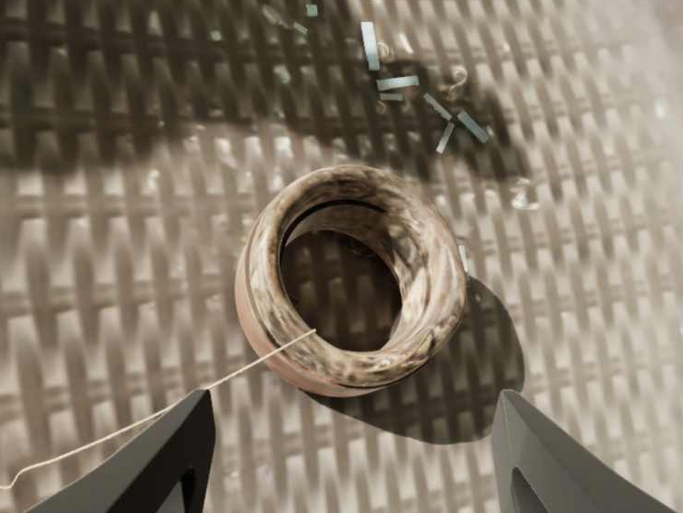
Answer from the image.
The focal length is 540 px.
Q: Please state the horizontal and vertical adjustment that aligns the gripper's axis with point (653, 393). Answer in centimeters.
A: The in-plane displacement from the gripper axis to point (653, 393) amounts to 17.0 cm right and 13.4 cm down.
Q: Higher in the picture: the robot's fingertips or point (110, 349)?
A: In the picture, point (110, 349) appears higher than the robot's fingertips.
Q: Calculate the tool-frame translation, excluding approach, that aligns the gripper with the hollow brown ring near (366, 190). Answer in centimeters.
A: The alignment correction needed for the hollow brown ring near (366, 190) in the gripper frame is 0.4 cm right and 1.1 cm down.
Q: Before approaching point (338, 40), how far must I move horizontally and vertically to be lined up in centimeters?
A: Needs 1.2 cm left and 3.9 cm up to point at point (338, 40).
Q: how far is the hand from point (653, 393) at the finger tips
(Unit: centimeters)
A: Distance is 26.5 cm.
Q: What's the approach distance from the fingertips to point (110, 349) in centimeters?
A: 10.5 cm along the approach axis.
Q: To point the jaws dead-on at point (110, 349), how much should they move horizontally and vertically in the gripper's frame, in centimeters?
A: In the gripper frame, pointing the fingers straight at point (110, 349) calls for a shift of 10.8 cm left and 6.7 cm down.
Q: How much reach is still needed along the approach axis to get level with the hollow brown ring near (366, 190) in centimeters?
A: The hollow brown ring near (366, 190) is 15.2 cm ahead.
